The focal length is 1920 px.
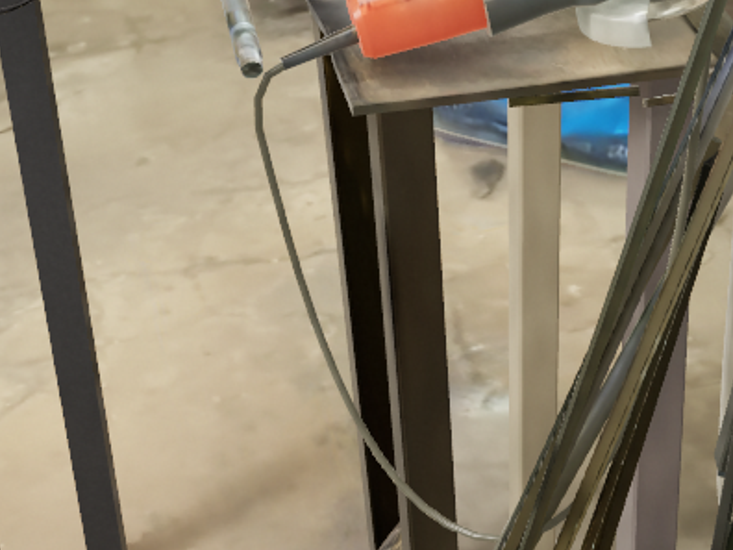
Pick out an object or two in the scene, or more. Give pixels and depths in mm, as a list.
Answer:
- long bar [665, 336]: 1252 mm

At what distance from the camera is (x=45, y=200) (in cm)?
204.4

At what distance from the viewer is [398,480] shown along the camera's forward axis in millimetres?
1528

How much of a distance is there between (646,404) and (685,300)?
0.101 metres

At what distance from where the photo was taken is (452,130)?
10.310ft

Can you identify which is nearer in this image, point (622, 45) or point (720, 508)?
point (720, 508)

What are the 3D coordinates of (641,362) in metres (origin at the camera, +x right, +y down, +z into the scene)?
(0.175, 0.055, 1.217)

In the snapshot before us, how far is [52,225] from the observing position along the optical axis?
2062 millimetres

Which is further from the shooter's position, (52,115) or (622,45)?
(52,115)

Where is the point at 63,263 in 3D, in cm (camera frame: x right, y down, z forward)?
(-32.7, -1.2, 209.0)

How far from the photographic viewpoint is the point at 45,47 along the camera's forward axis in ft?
6.471

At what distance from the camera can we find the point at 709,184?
3.660 feet

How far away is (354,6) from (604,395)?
334 millimetres

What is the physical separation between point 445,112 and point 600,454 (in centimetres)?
184.0

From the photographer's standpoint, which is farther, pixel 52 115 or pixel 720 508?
pixel 52 115

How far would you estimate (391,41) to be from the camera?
1396 mm

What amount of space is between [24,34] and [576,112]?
48.91 inches

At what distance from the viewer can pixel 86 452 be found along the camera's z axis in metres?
2.238
